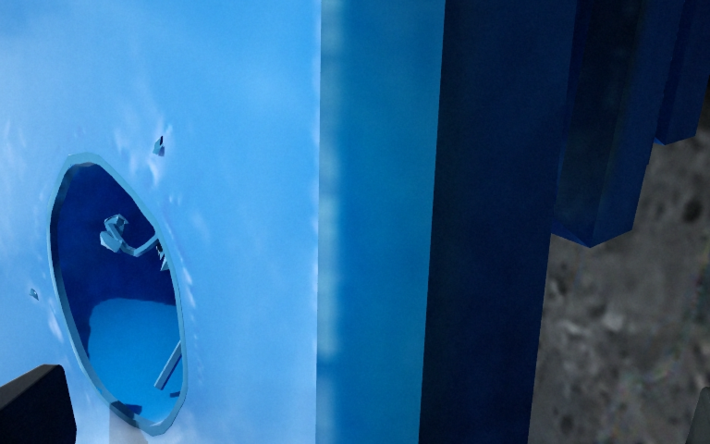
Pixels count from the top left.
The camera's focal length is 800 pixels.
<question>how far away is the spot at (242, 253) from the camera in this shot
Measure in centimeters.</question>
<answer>8.8 centimetres, roughly.</answer>
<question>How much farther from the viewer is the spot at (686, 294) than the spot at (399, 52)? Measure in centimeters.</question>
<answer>Around 22.8 centimetres deeper.</answer>
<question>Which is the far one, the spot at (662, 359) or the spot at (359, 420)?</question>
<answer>The spot at (662, 359), it's more distant.</answer>
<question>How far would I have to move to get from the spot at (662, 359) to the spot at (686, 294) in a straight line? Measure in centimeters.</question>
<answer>~3.0 centimetres</answer>
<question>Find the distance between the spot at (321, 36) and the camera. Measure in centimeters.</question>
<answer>The spot at (321, 36) sits about 7.1 centimetres away.</answer>
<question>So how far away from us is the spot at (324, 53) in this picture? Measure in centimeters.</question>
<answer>The camera is 7.2 centimetres from the spot at (324, 53).</answer>
